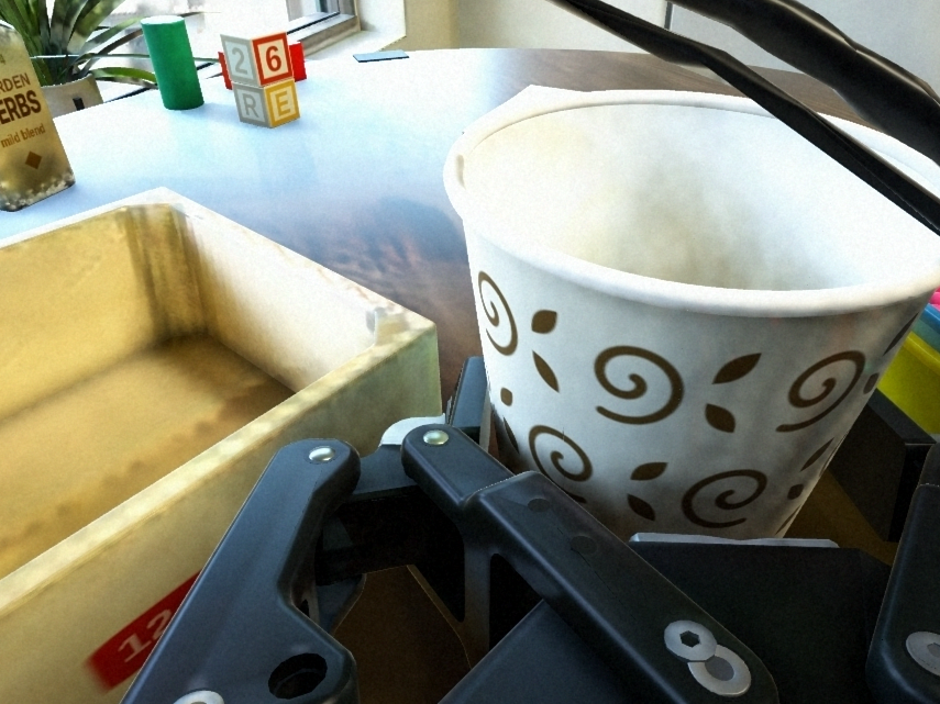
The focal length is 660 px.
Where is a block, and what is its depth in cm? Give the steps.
Location: (269, 58)
Opposite edges: (225, 63), (288, 49)
Size in pixels = √((288 - 225)² + (63 - 49)²) = 65 px
Actual size ≈ 4.2 cm
Distance from the camera = focal length · actual size / size in pixels = 660 · 4.2 / 65 = 42.6 cm
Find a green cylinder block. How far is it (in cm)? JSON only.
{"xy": [185, 78], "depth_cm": 47.7}
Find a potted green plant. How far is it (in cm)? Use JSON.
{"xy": [70, 32], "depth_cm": 76.6}
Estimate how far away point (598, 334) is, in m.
0.092
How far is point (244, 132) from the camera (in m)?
0.452
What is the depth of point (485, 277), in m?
0.107
